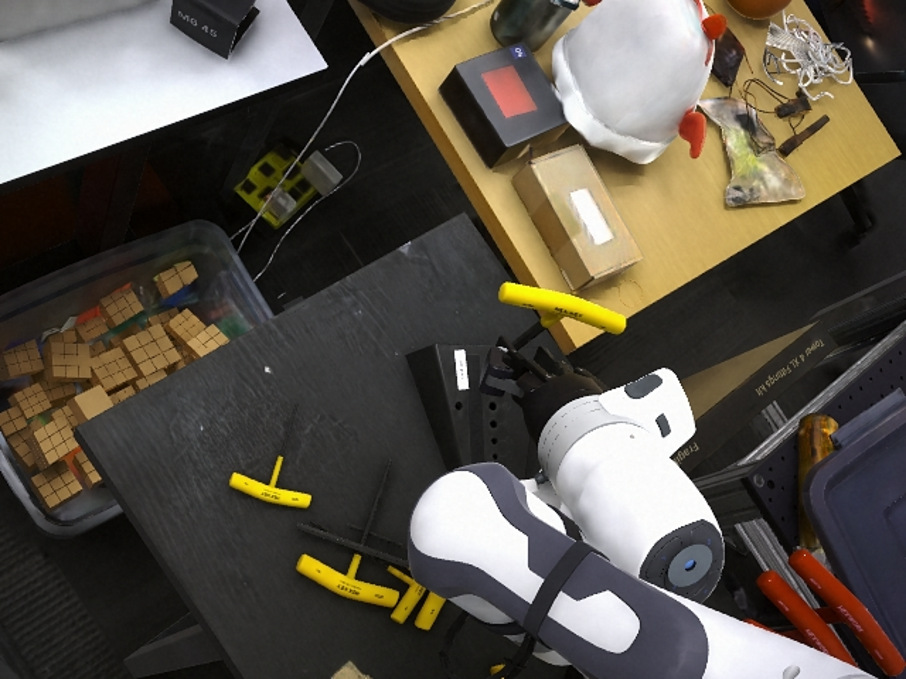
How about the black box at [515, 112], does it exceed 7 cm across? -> Yes.
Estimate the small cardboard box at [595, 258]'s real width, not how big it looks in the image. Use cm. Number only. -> 9.9
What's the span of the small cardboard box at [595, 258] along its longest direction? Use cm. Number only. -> 16.5
